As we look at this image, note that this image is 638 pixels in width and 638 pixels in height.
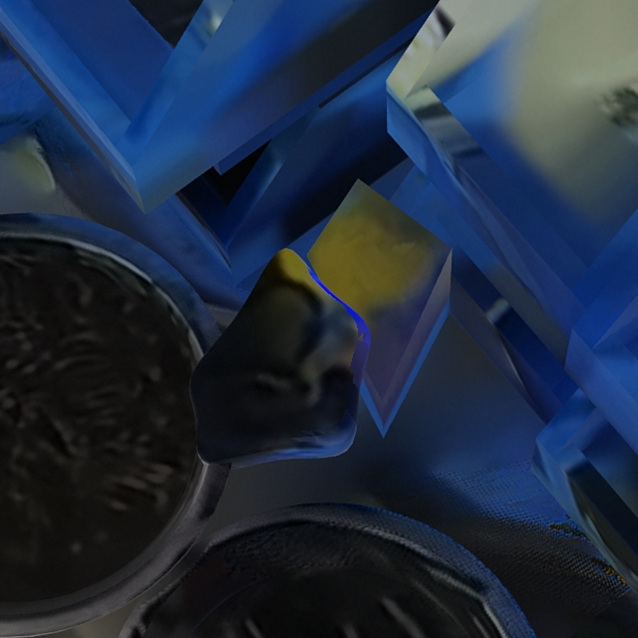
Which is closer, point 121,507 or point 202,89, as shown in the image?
point 202,89

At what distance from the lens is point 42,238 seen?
112.4cm

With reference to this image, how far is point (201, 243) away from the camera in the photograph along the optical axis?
117.9 centimetres

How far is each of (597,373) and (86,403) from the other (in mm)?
266

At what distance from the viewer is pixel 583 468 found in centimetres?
108.2

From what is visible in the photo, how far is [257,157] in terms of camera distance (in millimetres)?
1176

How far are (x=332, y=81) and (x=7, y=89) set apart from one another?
0.635 ft

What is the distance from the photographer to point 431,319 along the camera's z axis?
1.120 m

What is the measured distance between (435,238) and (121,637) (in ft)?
0.760

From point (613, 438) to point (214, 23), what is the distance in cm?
31.5

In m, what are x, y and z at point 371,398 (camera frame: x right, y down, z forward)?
(0.025, 0.038, 1.122)

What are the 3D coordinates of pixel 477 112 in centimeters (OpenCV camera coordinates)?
(6.9, -9.1, 103.2)

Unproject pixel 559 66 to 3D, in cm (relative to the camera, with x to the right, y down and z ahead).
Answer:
(10.6, -11.2, 103.8)

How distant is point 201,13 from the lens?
0.934 metres

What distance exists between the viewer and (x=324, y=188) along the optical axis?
3.773 feet

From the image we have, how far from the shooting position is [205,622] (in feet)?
3.572

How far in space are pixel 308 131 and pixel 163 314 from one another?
11.7 centimetres

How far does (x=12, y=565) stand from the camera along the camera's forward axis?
1.088 metres

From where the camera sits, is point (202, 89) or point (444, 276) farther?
point (444, 276)

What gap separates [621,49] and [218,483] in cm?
26.8
